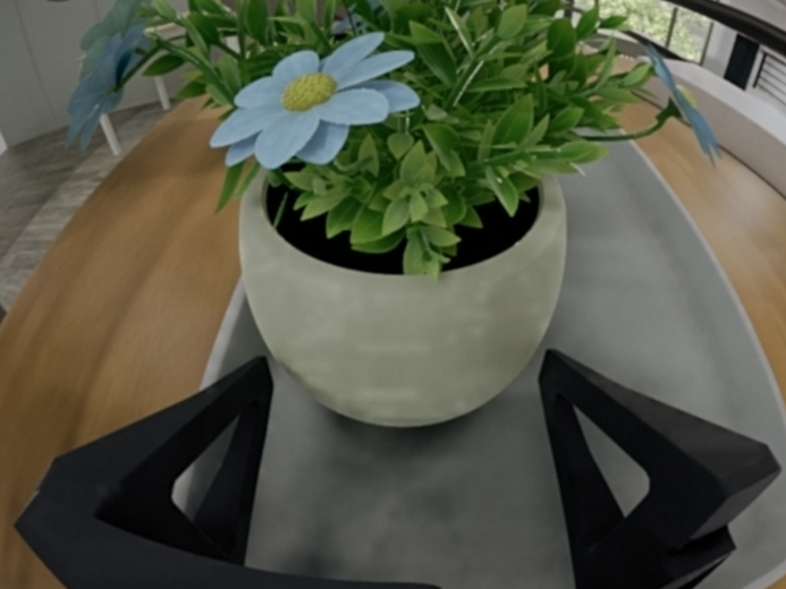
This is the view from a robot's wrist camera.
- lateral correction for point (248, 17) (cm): left 4.1
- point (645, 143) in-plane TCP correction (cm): right 25.8 and up 5.3
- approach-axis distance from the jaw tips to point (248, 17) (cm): 1.2
